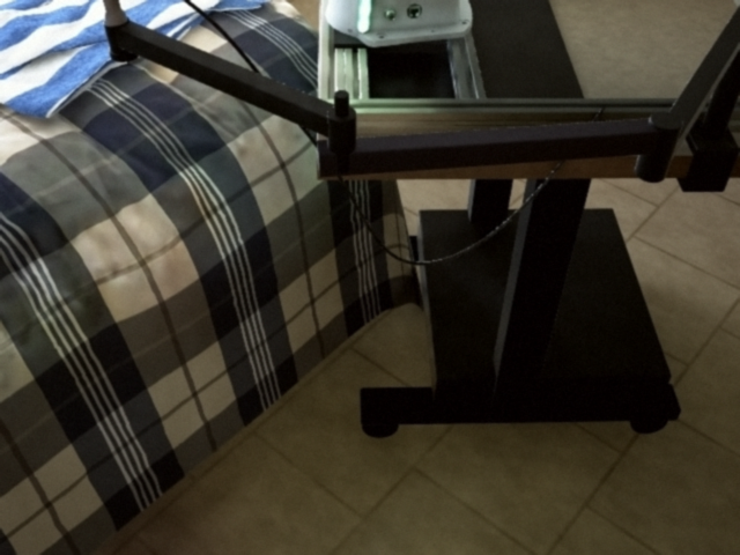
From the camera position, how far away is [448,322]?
1.68 m

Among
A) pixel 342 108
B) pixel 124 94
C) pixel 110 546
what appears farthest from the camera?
pixel 110 546

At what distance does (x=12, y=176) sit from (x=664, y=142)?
88.0 cm

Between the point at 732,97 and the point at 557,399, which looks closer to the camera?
the point at 732,97

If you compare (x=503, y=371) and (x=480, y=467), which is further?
(x=480, y=467)

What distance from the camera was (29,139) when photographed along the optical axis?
123.7 centimetres

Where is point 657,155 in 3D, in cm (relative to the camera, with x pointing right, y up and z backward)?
(25.0, 10.6, -74.2)

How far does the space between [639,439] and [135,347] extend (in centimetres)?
102.5

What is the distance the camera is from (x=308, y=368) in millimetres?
1629

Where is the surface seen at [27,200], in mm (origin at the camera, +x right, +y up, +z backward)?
(-471, 106, -1173)

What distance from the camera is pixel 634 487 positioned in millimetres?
1650

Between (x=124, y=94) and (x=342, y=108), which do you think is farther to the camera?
(x=124, y=94)

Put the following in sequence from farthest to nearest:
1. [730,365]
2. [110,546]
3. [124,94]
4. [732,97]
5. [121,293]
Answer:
1. [730,365]
2. [110,546]
3. [124,94]
4. [121,293]
5. [732,97]

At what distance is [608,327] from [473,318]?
26.4cm

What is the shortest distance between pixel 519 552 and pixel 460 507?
135mm

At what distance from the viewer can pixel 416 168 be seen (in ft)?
2.36

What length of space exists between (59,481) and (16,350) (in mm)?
242

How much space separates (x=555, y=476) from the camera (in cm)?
166.3

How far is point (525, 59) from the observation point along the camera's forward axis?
130.6 cm

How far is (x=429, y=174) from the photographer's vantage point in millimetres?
1156

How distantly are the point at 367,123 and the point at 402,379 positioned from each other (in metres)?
0.79

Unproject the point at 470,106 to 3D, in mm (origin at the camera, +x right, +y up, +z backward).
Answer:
(137, 234, -1170)

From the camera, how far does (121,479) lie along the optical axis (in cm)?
136.1
